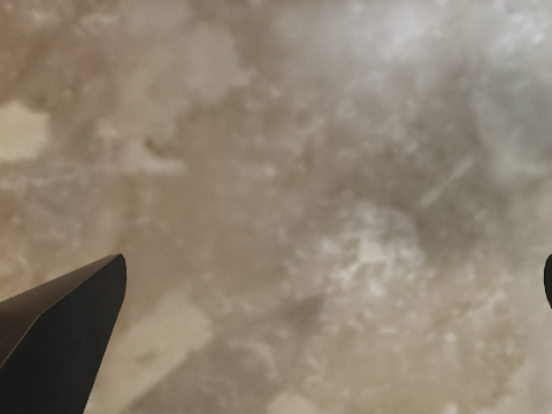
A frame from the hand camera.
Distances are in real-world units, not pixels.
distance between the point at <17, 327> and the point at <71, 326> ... 1.3 centimetres.
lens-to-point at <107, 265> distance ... 10.1 centimetres.
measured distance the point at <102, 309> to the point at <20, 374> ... 2.9 centimetres.
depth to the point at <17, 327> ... 7.3 centimetres.
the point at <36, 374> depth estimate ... 7.4 centimetres.
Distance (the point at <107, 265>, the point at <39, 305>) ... 2.1 centimetres.
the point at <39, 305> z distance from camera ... 8.0 centimetres.
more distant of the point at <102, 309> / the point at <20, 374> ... The point at <102, 309>.
